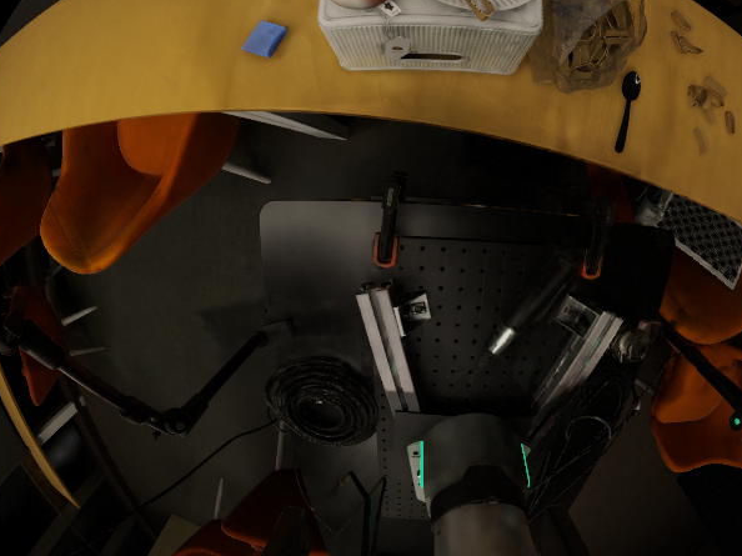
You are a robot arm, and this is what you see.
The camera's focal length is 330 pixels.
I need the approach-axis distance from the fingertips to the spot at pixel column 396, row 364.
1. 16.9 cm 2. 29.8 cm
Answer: 2
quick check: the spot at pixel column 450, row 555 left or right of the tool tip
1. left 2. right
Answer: 2
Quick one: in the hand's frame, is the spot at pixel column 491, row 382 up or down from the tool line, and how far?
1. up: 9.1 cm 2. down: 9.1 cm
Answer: 2
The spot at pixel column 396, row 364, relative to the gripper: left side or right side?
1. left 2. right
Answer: 1
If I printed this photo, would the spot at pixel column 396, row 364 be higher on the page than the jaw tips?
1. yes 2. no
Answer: 1
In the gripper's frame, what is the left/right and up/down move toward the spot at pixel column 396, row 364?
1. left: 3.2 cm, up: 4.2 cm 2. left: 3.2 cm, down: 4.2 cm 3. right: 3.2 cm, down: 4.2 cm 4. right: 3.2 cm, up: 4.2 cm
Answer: 2
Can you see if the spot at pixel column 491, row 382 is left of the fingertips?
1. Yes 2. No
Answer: 2
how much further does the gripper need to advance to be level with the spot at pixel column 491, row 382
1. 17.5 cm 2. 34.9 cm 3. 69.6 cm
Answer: 2
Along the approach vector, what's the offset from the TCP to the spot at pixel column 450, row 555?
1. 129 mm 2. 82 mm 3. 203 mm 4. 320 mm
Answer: 1
